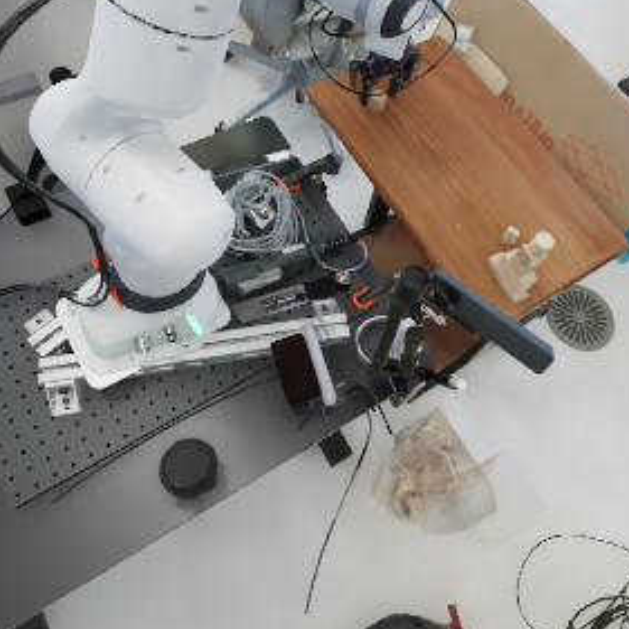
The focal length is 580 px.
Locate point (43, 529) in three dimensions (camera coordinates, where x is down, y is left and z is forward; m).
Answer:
(0.286, 0.366, 0.832)

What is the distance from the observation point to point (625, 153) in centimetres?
98.8

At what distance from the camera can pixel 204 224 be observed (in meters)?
0.55

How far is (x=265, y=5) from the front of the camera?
1.41 m

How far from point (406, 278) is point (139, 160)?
1.021ft

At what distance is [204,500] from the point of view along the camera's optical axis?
0.86 m

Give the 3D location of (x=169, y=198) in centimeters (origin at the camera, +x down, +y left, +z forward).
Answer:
(-11.2, 13.6, 53.7)

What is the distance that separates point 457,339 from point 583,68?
2.853 ft

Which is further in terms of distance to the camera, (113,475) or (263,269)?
(263,269)

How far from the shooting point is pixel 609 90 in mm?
968

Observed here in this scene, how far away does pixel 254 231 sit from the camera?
1.01m

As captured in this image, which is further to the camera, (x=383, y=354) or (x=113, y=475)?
(x=113, y=475)

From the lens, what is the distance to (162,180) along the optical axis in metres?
0.54

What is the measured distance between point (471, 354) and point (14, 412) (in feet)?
3.65

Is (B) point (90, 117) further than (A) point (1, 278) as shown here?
No

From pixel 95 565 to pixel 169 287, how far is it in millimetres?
391

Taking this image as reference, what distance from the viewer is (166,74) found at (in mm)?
460
